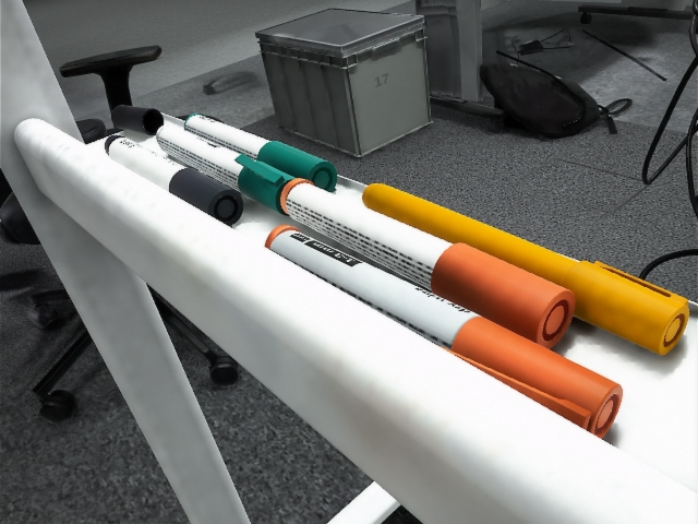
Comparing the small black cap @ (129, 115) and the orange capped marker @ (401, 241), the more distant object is the small black cap.
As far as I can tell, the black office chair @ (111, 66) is 141 cm from the camera.
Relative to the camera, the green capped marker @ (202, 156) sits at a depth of 31 cm.
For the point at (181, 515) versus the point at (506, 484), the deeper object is the point at (181, 515).
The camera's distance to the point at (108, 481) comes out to 113 cm.
